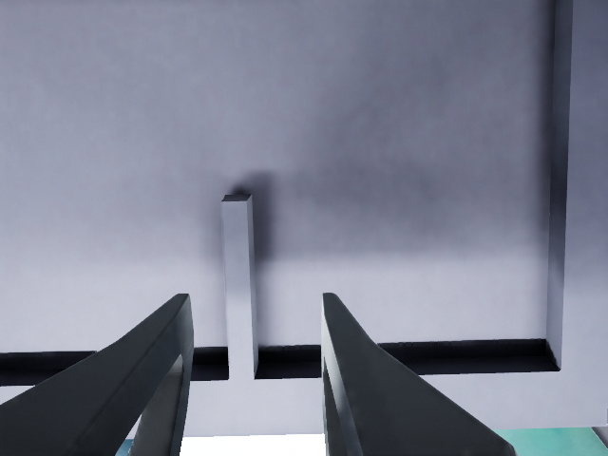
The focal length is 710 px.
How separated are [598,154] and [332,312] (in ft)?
0.308

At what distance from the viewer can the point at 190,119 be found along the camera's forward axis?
19.9cm

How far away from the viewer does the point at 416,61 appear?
19.6 cm

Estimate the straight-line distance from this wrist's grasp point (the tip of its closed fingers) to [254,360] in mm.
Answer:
42

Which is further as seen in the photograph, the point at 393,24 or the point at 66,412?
the point at 393,24

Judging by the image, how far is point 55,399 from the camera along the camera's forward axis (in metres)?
0.101

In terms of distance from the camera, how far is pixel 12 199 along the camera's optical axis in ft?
0.664

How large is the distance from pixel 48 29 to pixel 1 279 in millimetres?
73

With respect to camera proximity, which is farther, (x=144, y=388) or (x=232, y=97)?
(x=232, y=97)

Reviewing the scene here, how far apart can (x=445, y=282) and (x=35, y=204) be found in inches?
4.75

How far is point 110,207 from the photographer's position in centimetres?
20.3

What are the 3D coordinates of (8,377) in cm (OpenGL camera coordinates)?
(-8.6, -4.4, -20.5)

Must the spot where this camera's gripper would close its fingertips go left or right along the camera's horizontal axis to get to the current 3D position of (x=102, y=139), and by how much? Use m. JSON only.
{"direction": "left", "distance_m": 0.046}

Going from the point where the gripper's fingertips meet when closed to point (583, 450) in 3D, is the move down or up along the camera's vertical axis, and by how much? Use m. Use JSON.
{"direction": "down", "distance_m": 0.240}

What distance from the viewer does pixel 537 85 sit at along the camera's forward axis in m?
0.197

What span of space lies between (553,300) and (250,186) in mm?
93

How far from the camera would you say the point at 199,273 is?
206 mm

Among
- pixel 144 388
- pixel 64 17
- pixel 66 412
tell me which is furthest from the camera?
pixel 64 17

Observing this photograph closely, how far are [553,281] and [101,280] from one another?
0.131 metres

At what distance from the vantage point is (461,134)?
199 millimetres

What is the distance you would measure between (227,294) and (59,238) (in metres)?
0.053

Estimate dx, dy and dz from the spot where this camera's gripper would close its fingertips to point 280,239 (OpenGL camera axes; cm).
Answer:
(0.4, 1.7, -4.2)

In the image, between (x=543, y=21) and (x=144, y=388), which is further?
(x=543, y=21)

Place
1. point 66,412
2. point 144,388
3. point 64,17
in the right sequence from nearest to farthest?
point 66,412 < point 144,388 < point 64,17

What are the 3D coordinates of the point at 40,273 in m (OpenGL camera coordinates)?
(-0.077, -0.013, -0.206)

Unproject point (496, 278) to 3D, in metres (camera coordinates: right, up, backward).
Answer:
(0.056, -0.015, -0.206)

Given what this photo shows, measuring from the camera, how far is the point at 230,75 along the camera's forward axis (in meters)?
0.197
